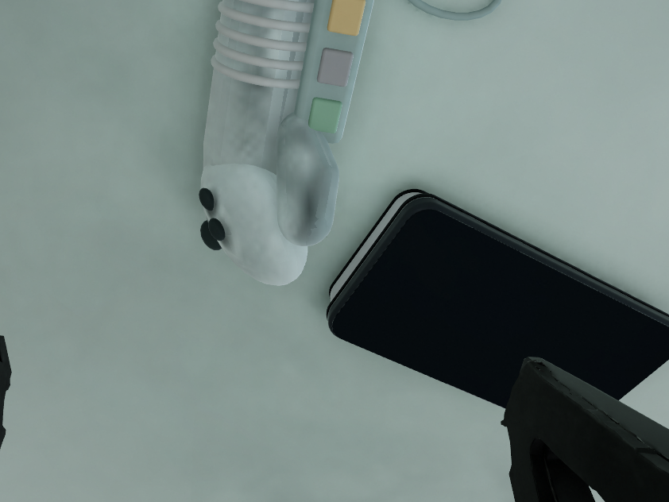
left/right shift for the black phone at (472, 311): right by 9.0 cm
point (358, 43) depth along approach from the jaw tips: 11.4 cm
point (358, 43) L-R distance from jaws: right by 2.8 cm
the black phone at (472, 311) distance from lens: 25.3 cm
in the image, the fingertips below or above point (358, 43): below
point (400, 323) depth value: 25.8 cm
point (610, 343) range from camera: 26.0 cm
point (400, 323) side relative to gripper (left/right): right
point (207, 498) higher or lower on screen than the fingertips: lower
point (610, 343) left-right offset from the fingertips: right by 15.7 cm
